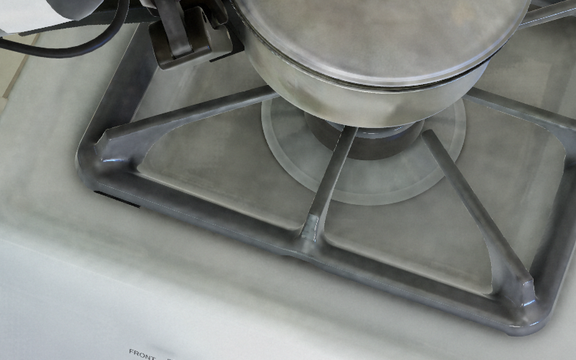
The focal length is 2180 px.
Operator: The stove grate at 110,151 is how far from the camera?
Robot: Looks like 114.6 cm.
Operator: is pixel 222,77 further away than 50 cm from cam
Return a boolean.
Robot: true
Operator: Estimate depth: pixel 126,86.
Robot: 117.8 cm or so.
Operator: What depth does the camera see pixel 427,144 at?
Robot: The depth is 115.2 cm.
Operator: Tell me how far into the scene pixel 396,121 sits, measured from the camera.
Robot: The camera is 111.8 cm from pixel 396,121.
